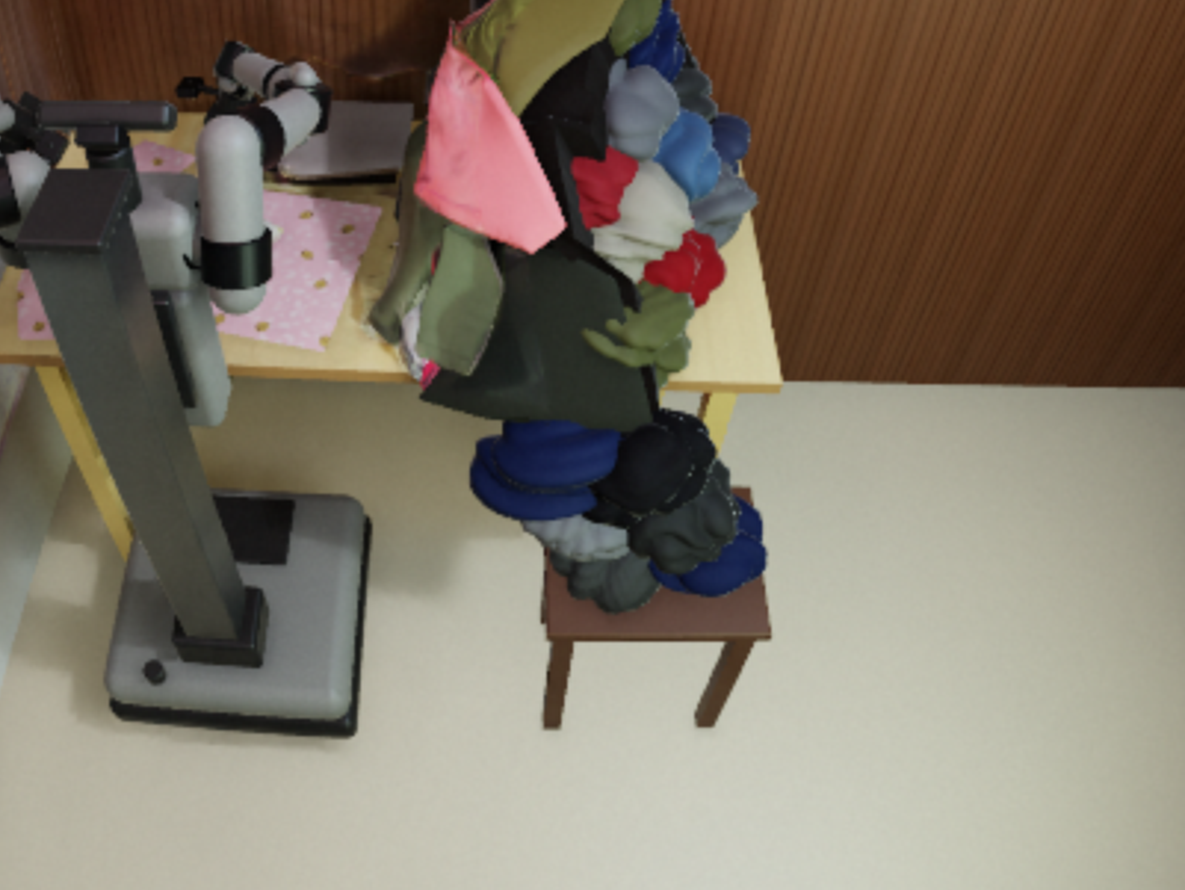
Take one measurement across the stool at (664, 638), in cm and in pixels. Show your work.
Physical size ≈ 36.6 cm
Endpoints: (546, 638), (770, 638)
Apparent size = 770 - 546 = 224 px
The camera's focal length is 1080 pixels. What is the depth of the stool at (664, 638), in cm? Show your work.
Distance = focal length * physical size / apparent size = 1080 * 36.6 / 224 = 176.5 cm
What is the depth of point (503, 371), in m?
1.565
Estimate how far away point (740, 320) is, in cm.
178.3
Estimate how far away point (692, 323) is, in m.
1.762
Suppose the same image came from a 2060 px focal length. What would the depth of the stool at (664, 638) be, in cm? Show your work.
Distance = focal length * physical size / apparent size = 2060 * 36.6 / 224 = 336.6 cm
